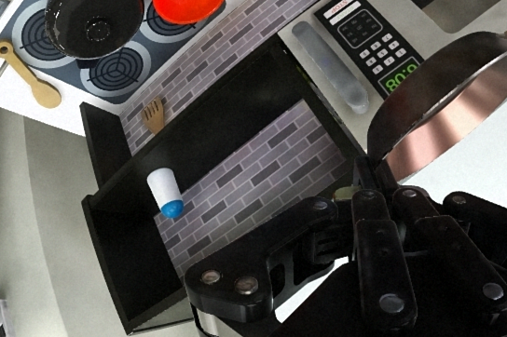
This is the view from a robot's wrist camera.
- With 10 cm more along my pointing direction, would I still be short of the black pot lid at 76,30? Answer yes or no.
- yes
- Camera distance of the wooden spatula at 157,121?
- 53.9 cm
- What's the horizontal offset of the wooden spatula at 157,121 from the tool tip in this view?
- 25.1 cm to the left
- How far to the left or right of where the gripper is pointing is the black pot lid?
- 28.0 cm to the left
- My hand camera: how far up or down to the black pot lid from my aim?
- 7.2 cm up
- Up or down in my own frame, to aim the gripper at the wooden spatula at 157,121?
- down
